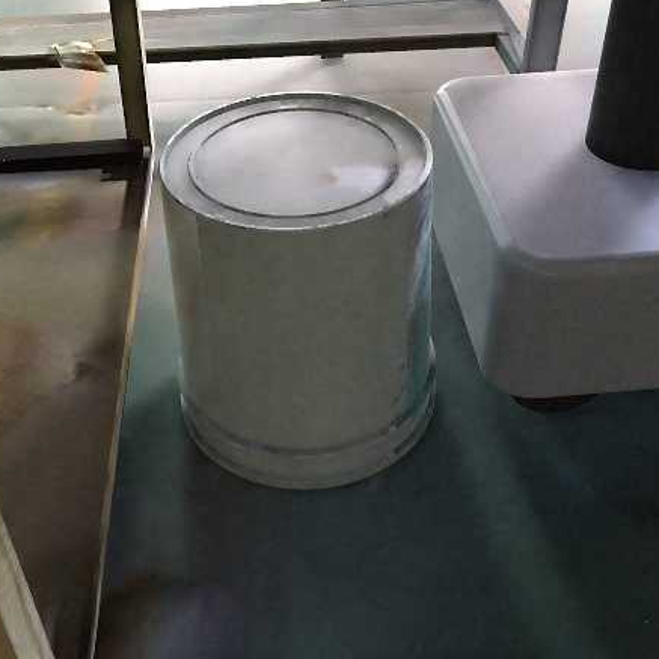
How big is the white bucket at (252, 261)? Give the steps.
Actual size ≈ 46.7 cm
Opposite edges: (294, 92), (300, 489)
Size in the image = √((300 − 294)² + (489 − 92)²) = 397 px
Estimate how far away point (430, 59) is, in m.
1.904
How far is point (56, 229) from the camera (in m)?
1.238
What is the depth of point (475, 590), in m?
0.895
